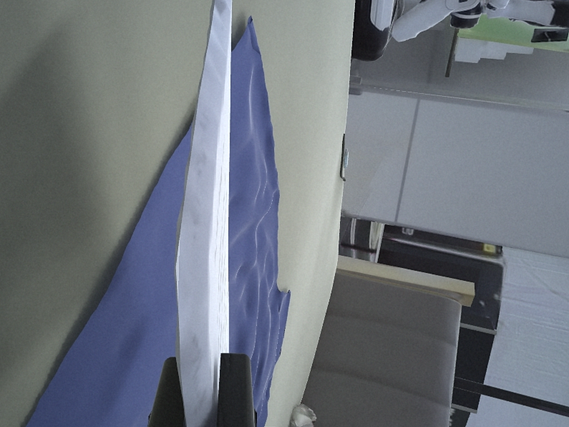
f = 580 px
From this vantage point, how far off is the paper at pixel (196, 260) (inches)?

3.6 in

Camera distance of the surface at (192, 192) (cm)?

9.5 cm

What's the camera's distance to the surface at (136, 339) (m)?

0.371 m

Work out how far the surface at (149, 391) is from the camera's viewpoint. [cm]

39.7 cm

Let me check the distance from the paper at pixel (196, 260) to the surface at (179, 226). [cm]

0.6 cm

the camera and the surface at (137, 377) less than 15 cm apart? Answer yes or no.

no

